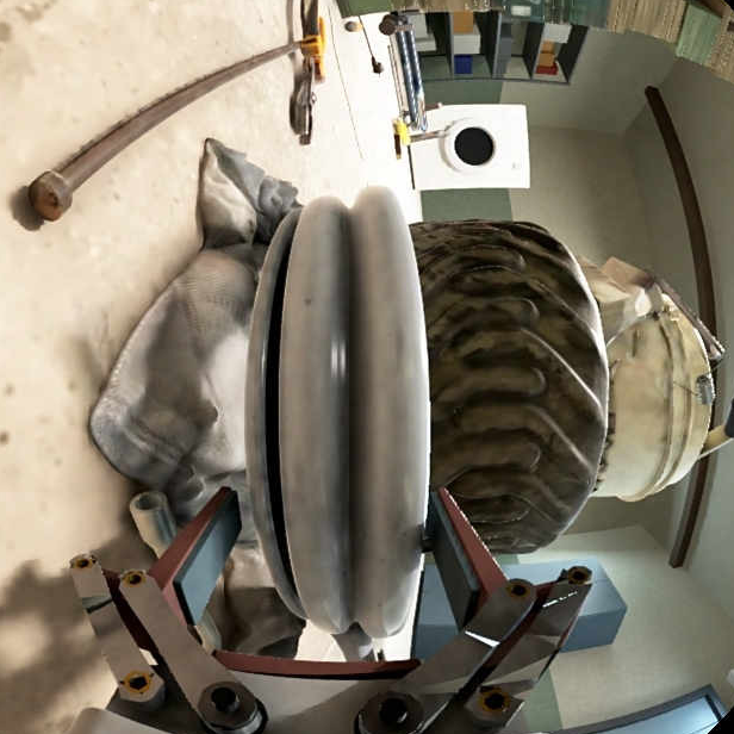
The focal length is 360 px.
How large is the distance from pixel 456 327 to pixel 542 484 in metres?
0.270

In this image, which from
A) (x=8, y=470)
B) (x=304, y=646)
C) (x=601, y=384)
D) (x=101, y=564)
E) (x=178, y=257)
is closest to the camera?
(x=8, y=470)

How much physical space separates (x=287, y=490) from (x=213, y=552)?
0.035 metres

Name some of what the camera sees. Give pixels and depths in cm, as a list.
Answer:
- long rusty rod (57, 194): 6.6 cm
- yellow black pliers (310, 10): 23.1 cm
- large grey ring (352, 322): 13.6 cm

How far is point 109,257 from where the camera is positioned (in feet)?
0.346

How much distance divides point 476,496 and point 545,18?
0.861 metres

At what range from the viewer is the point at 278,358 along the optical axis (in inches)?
5.92

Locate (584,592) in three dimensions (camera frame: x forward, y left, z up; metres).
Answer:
(0.065, -0.055, -0.056)

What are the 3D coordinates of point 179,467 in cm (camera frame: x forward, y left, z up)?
(13.1, 7.8, -4.3)

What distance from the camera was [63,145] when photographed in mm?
74

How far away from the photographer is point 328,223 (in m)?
0.154

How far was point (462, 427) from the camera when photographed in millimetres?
470

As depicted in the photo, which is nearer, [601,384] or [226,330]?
[226,330]

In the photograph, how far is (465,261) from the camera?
53.1 centimetres

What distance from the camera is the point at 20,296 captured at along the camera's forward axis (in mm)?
70

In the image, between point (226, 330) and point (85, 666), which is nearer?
point (85, 666)

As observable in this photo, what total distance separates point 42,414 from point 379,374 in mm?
114

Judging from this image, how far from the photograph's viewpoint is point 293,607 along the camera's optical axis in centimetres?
14.9
